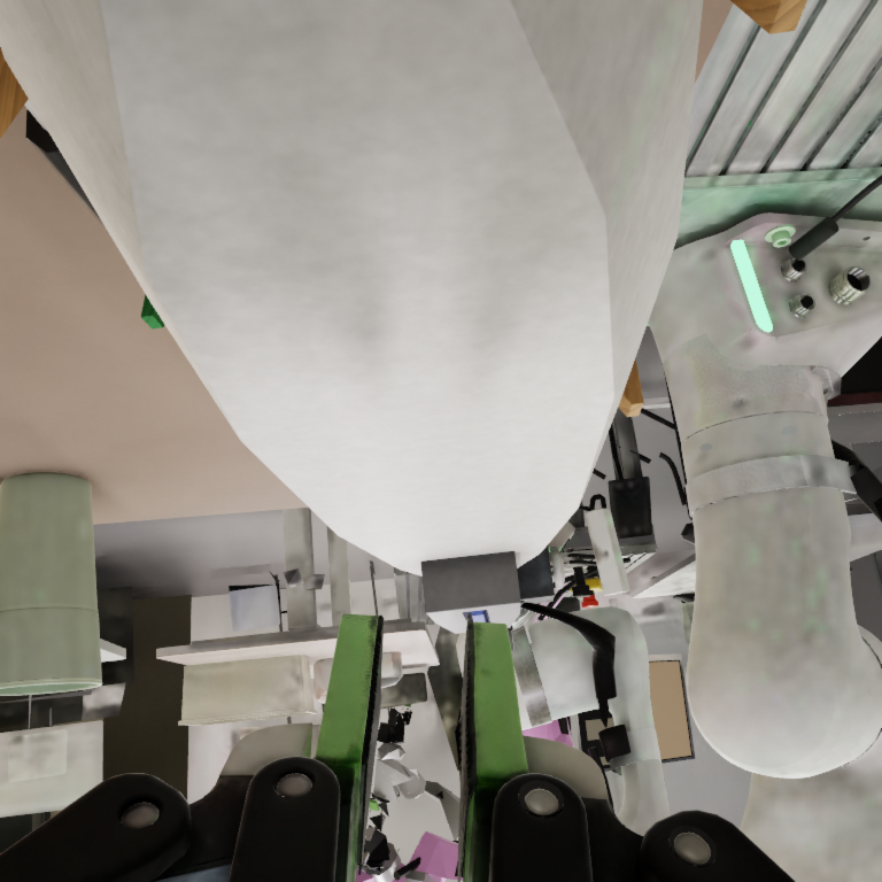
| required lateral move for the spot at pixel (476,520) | right |
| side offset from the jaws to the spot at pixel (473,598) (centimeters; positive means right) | 1.6 |
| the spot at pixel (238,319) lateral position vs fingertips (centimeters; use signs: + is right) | -3.2 |
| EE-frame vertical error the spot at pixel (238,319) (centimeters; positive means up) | 5.9 |
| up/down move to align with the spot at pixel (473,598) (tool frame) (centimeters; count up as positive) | -12.6 |
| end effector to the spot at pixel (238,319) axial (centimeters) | 1.8 |
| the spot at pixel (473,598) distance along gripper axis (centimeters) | 21.7 |
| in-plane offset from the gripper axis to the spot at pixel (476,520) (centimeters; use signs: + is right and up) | (1.5, -6.0) |
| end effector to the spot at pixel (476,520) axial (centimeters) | 16.9 |
